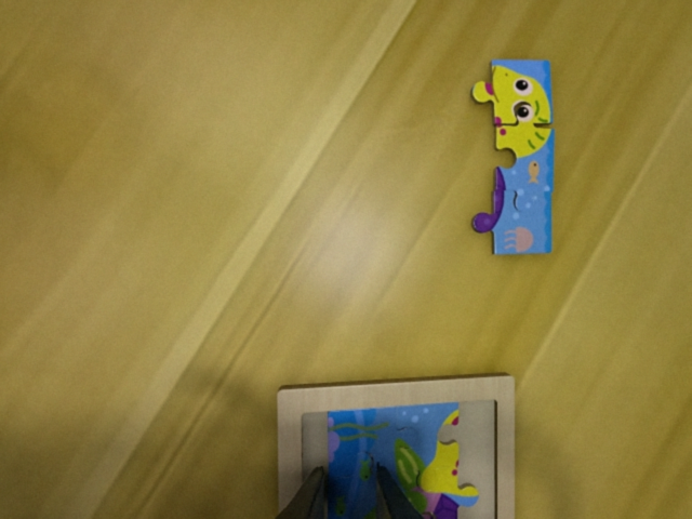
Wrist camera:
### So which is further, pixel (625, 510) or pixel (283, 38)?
Pixel (625, 510).

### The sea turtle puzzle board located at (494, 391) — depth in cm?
About 12.1 centimeters.

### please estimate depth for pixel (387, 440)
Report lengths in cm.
About 11.6 centimeters.

